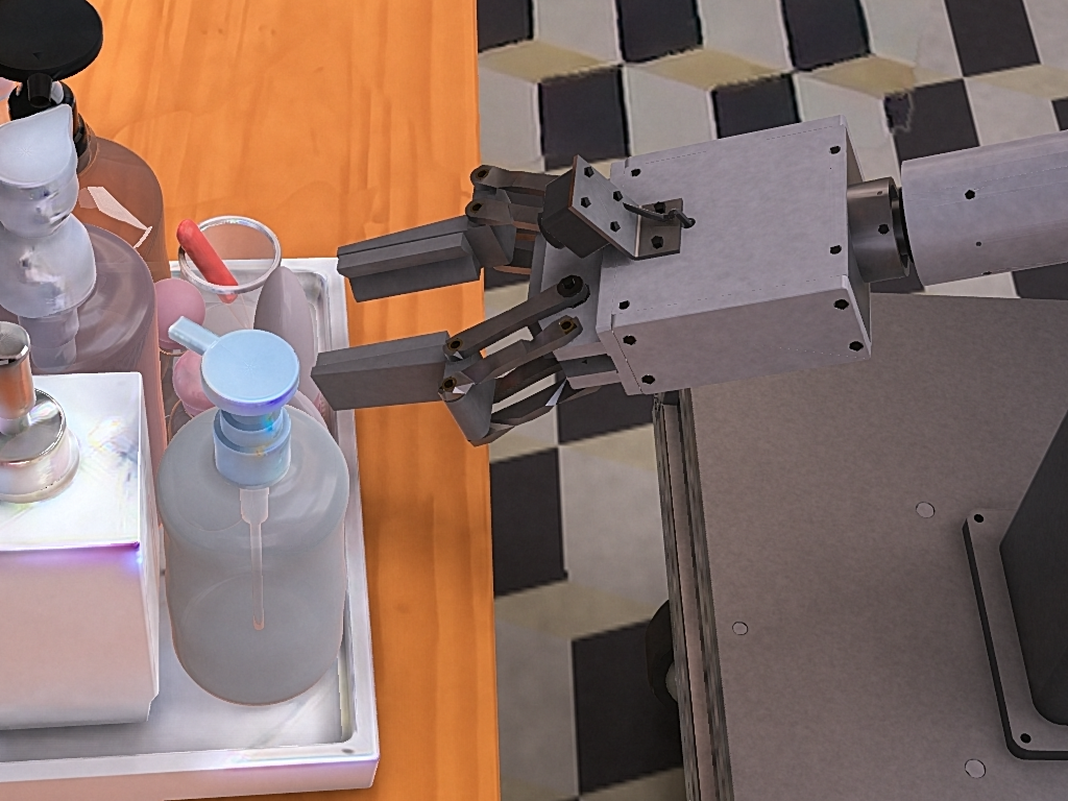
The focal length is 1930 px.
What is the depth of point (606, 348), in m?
0.71
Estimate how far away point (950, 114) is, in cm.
213.3
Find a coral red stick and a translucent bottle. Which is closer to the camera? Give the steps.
Coral red stick: at (186, 237), depth ≈ 81.1 cm
Translucent bottle: at (238, 559), depth ≈ 66.3 cm
Compare the depths: 66.3 < 81.1
Closer: translucent bottle
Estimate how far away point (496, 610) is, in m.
1.68
